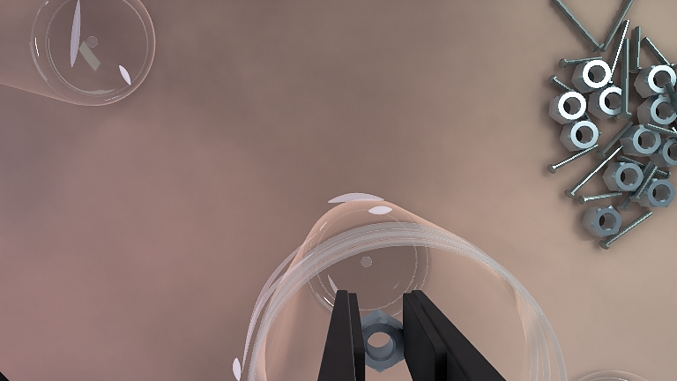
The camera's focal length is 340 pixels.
From the viewpoint of this photo, the point at (334, 81) is 22 cm away.
Taking depth into account, the point at (334, 81) and the point at (645, 21) are 20 cm apart.
The Euclidean distance from the point at (298, 19) to the point at (415, 84) measures 9 cm.
The metal fastener near (638, 33) lies at roughly 21 cm from the camera.
The depth of the point at (587, 270) is 22 cm.
The camera sees the point at (645, 21) at a depth of 21 cm.
Of the point at (415, 84) and the nut near (383, 362), the shallower in depth is the nut near (383, 362).
The point at (298, 19) has a depth from the camera of 22 cm.
